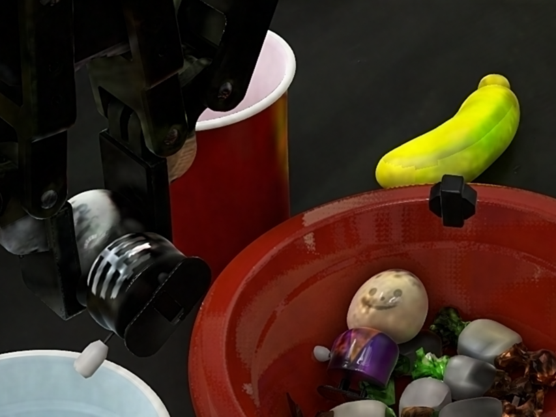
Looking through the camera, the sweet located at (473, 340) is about 56 centimeters away.
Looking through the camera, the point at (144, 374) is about 59 centimeters away.
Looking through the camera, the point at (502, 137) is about 66 centimeters away.
